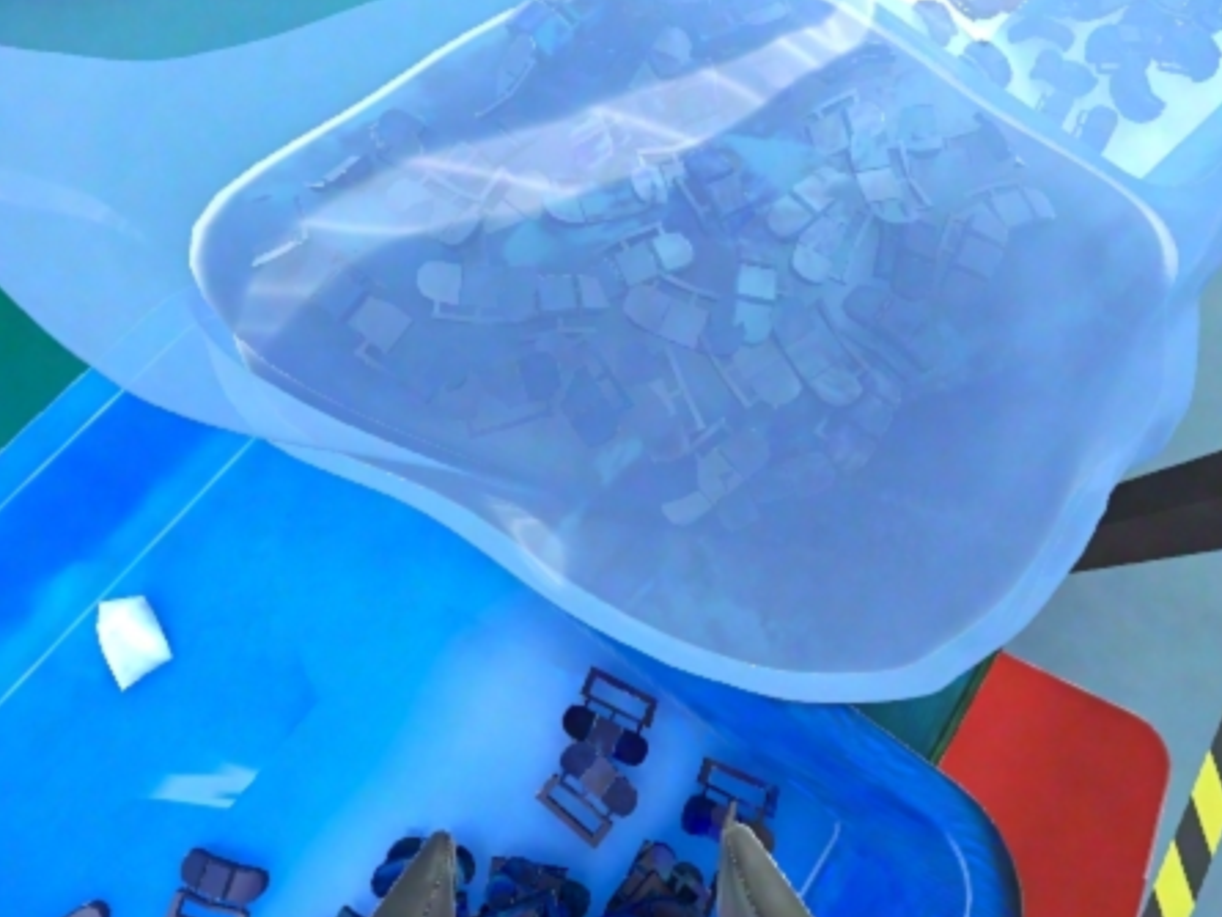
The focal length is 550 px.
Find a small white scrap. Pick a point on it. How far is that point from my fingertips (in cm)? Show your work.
Where the fingertips would meet: at (589, 852), depth ≈ 9.2 cm
Small white scrap: at (122, 627), depth ≈ 19.6 cm
Ahead = object depth − fingertip depth = 19.6 − 9.2 = 10.4 cm
Right of the fingertips ≈ -17.0 cm
Down from the fingertips ≈ -1.5 cm
Straight-line distance = √(ahead² + right² + down²) = √(10.4² + (-17.0)² + (-1.5)²) = 20.0 cm
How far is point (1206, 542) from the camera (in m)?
0.42
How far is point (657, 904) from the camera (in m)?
0.16
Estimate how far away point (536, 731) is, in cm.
19.3
